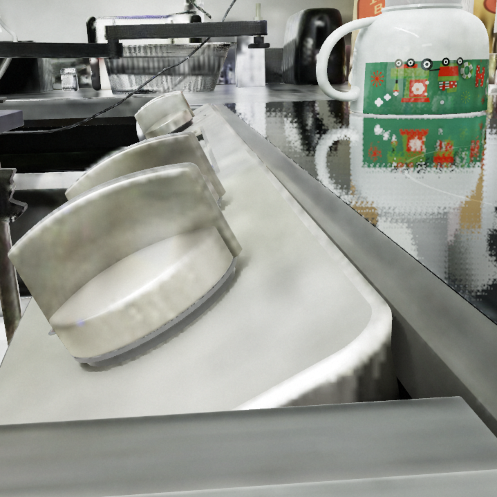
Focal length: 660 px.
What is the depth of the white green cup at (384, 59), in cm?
55.3
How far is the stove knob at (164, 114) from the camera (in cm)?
64.8
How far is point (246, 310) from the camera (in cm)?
14.5
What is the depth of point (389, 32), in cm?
55.0
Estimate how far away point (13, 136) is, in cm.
188.3
